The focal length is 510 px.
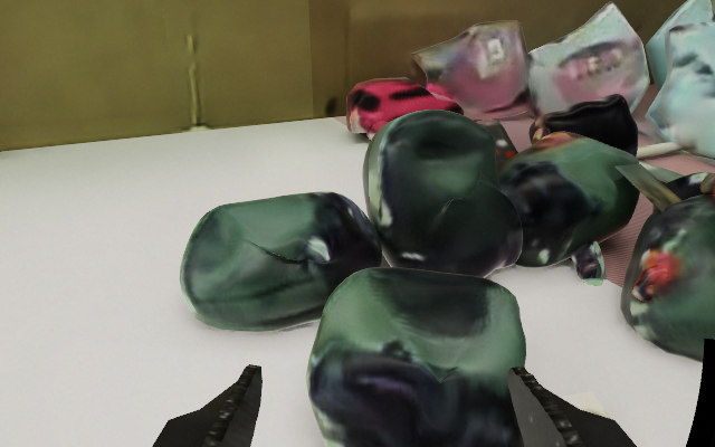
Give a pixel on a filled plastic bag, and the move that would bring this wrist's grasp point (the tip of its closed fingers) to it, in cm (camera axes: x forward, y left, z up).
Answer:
(467, 69), offset (104.5, -24.8, 40.0)

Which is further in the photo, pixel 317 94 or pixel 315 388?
pixel 317 94

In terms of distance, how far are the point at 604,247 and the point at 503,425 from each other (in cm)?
41.6

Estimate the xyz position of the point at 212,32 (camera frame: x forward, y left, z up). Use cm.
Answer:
(110.6, 31.2, 41.1)

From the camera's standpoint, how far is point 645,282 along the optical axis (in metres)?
0.486

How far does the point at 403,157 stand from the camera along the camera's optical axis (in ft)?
1.771

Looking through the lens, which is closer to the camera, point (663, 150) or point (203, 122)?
point (663, 150)

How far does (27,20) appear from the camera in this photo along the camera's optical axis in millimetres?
978

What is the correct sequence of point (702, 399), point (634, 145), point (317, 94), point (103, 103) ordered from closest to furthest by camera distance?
1. point (702, 399)
2. point (634, 145)
3. point (103, 103)
4. point (317, 94)

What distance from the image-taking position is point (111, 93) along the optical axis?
107.8cm

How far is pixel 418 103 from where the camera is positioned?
106.1 centimetres

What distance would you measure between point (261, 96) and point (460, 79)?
0.466 m

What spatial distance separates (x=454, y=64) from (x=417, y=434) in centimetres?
101.1

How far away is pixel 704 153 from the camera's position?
991mm

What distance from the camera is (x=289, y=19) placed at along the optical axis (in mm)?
1158

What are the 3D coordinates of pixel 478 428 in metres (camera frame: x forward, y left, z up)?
(0.331, -0.078, -0.132)

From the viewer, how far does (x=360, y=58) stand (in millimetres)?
1260

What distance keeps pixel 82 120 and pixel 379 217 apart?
0.812 meters
